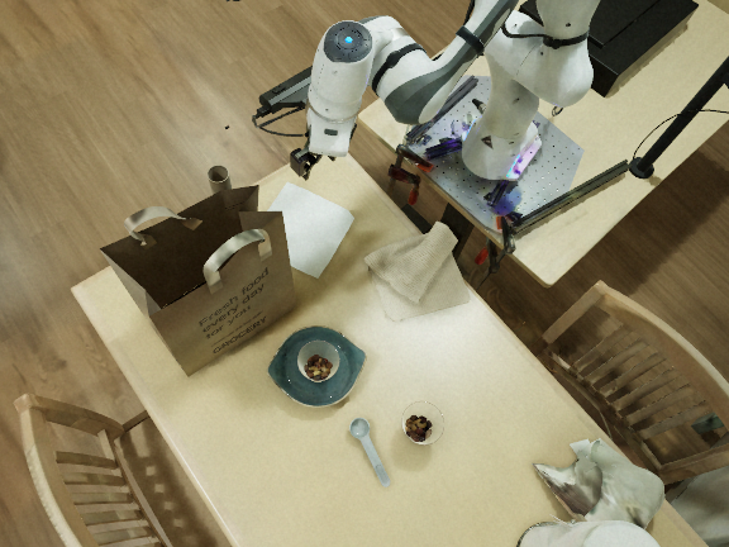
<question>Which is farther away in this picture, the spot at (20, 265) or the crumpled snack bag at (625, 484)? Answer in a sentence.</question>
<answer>Checking the spot at (20, 265) against the crumpled snack bag at (625, 484), the farther from the camera turns out to be the spot at (20, 265).</answer>
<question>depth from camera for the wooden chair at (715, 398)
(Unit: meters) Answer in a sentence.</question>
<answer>Seen from the camera, the wooden chair at (715, 398) lies at a depth of 1.3 metres.</answer>
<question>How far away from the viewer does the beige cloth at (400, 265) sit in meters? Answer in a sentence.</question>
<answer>Seen from the camera, the beige cloth at (400, 265) lies at a depth of 1.4 metres.</answer>
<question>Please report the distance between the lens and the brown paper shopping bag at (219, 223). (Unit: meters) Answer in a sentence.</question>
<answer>The distance from the camera to the brown paper shopping bag at (219, 223) is 1.2 metres.</answer>
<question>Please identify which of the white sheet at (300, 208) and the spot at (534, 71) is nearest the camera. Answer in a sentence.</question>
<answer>Of the white sheet at (300, 208) and the spot at (534, 71), the shallower in depth is the spot at (534, 71).</answer>
